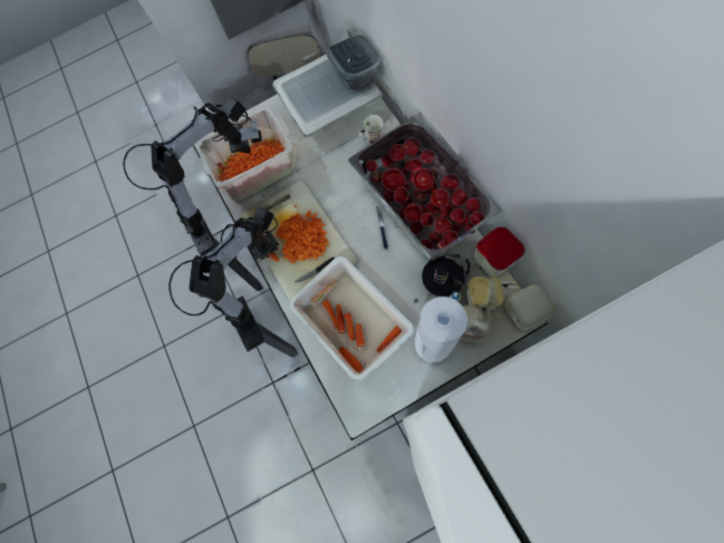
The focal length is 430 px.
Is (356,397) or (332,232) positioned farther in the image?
(332,232)

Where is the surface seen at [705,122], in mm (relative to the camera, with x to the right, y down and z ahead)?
(576, -251, 767)

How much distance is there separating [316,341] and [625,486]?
117.5 centimetres

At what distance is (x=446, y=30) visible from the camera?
1.303m

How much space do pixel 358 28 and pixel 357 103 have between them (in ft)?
1.105

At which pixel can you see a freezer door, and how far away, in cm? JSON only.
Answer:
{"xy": [480, 541], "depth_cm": 57.0}

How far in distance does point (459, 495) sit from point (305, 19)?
231.9cm

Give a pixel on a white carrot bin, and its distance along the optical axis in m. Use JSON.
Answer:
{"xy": [362, 296], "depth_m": 1.667}

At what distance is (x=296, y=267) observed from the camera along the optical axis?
67.84 inches

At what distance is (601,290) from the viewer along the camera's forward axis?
130.7 centimetres

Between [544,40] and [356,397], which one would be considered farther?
[356,397]

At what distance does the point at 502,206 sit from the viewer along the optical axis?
158.1cm

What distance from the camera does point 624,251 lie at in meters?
1.127

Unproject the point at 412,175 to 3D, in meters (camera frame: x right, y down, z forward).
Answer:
(0.196, -0.381, 1.750)

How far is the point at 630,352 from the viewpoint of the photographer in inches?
24.92

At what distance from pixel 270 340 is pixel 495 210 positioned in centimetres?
110.5

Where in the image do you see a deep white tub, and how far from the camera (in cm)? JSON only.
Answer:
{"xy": [252, 184], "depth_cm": 179.8}

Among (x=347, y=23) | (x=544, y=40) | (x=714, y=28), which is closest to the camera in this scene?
(x=714, y=28)

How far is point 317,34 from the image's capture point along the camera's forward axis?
8.068ft

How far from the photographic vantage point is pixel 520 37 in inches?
41.25
